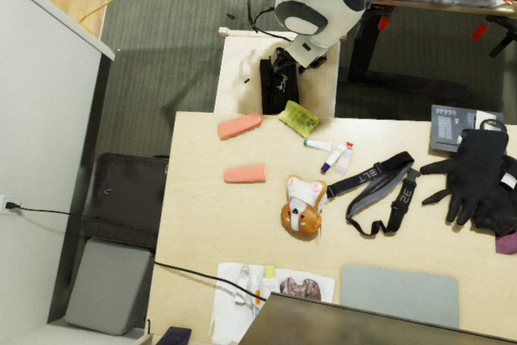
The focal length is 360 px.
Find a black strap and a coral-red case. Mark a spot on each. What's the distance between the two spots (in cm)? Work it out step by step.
Black strap: pixel (386, 171), depth ≈ 87.7 cm
Coral-red case: pixel (242, 121), depth ≈ 95.6 cm
Offset in the image plane ≈ 37.0 cm
Depth offset = 95.6 − 87.7 = 7.9 cm
Straight-line distance = √(offset in the image plane² + depth offset²) = √(37.0² + 7.9²) = 37.8 cm
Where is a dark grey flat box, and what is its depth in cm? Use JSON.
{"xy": [452, 117], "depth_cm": 88.6}
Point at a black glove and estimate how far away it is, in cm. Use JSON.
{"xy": [471, 170], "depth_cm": 81.5}
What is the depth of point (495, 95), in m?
1.614
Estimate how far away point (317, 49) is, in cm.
83.5
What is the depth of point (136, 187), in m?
1.560
